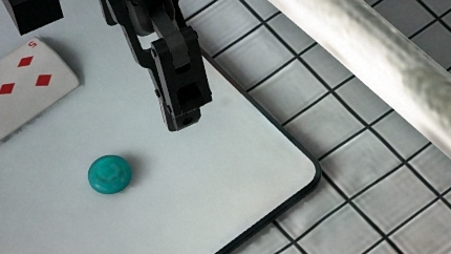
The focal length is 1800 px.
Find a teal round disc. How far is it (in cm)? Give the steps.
Position in the image: (117, 175)
Edge pixels: (88, 174), (131, 174)
Apparent span = 131 - 88 = 43 px
Real span ~ 2.9 cm
Distance = focal length * real span / apparent span = 1800 * 2.9 / 43 = 121.4 cm
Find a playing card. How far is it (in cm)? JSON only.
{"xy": [36, 89], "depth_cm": 123.3}
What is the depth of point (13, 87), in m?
1.232
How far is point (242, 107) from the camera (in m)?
1.226
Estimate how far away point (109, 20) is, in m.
1.127
